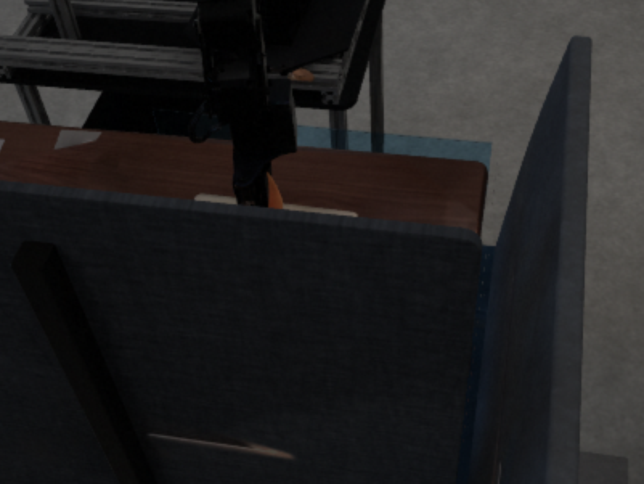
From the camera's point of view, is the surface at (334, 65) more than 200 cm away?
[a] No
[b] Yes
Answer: a
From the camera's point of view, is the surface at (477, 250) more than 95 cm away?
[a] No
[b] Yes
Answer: a
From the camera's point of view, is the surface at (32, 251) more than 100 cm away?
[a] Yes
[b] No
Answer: b
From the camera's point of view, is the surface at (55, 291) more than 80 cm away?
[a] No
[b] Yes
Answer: a
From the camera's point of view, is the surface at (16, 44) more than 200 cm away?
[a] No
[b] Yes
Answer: a
